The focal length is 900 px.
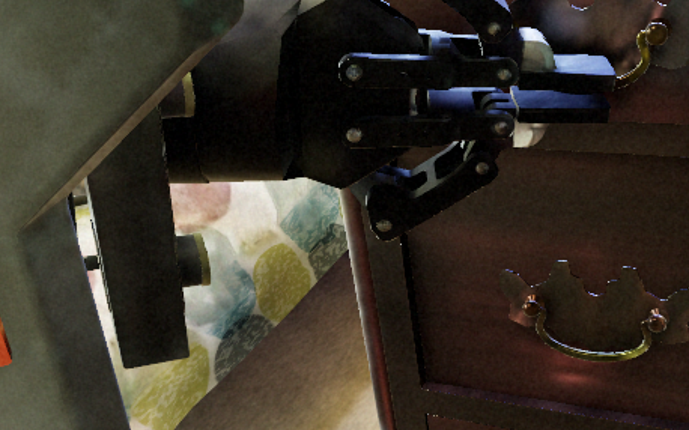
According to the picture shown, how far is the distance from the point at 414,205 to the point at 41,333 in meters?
0.23

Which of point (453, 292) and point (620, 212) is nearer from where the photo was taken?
point (620, 212)

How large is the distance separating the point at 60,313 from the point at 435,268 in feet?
1.08

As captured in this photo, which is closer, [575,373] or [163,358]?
[163,358]

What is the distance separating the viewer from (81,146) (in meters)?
0.13

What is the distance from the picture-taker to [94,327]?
16.0 centimetres

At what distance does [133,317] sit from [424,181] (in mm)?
146

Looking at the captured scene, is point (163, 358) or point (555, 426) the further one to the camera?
point (555, 426)

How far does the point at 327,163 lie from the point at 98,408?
0.694 ft

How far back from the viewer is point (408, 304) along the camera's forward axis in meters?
0.48

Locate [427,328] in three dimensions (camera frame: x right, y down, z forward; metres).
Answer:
(0.046, 0.062, 0.490)

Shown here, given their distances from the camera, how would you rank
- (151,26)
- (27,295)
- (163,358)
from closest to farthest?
(151,26)
(27,295)
(163,358)

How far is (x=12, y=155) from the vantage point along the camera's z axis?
0.448 ft

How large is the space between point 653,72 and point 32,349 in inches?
11.06

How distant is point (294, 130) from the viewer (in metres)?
0.35

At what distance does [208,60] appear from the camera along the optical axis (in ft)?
1.06

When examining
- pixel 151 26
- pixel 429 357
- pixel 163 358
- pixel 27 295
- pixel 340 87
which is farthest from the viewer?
pixel 429 357

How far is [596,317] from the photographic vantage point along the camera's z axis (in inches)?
17.19

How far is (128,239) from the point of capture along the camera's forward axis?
281mm

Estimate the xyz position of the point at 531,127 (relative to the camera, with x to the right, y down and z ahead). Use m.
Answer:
(0.075, -0.035, 0.359)

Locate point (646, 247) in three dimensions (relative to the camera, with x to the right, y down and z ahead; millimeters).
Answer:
(140, 15, 408)

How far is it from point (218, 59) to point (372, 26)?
2.25 inches

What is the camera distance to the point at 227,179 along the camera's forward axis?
0.36 meters
